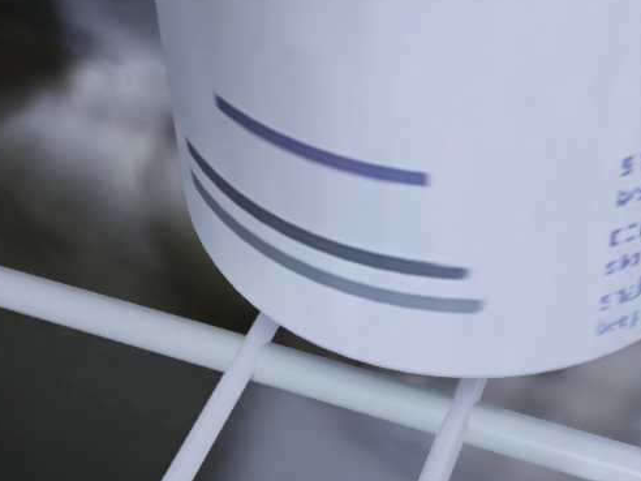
The white tub near (536, 29) is at a depth of 11.4 centimetres.
Ranking the point at (236, 261) and the point at (619, 183) by depth, the farther comes out as the point at (236, 261).
How much farther the point at (575, 340) is than the point at (267, 30) from the camera: 2.2 centimetres.
